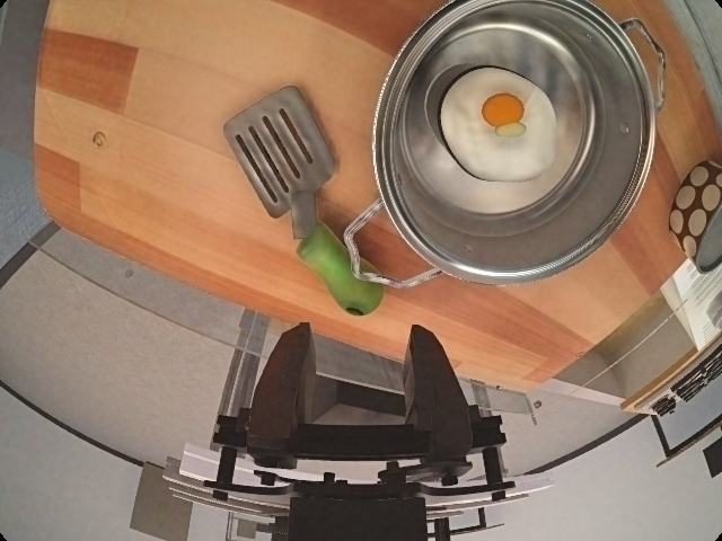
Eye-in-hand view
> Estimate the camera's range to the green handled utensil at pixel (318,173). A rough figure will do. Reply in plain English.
Close to 4 inches.
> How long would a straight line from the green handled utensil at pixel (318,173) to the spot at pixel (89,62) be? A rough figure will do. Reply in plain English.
Just about 4 inches.
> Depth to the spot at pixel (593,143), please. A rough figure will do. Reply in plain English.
Depth: 4 inches.
